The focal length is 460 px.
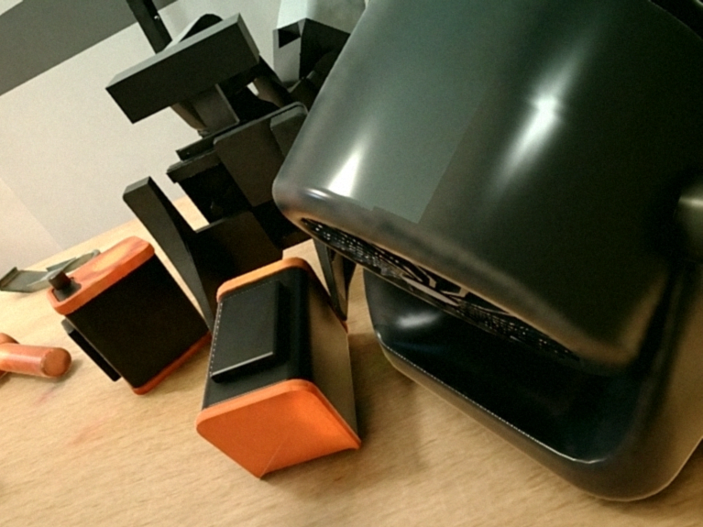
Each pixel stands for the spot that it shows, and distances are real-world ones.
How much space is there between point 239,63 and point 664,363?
10.23 inches

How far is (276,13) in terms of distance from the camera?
1.733m

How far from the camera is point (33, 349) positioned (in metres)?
0.428

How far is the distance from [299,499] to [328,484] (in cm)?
1.6

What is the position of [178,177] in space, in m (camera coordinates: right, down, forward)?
(-0.111, -0.055, 0.296)

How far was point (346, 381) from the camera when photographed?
25.5 centimetres

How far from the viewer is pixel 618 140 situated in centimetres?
11.1

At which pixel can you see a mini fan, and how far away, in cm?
[275, 323], 22.1 cm

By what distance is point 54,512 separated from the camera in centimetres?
28.4

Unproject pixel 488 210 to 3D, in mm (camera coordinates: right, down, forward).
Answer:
(33, -13, 110)

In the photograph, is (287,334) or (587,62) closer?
(587,62)

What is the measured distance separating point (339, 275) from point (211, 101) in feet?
0.473

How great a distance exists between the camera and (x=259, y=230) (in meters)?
0.322

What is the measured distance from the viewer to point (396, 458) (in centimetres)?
22.2

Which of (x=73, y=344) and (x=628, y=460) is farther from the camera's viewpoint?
(x=73, y=344)

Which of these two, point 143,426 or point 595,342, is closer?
point 595,342

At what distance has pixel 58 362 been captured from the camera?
418 millimetres

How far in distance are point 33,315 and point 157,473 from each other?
428 millimetres
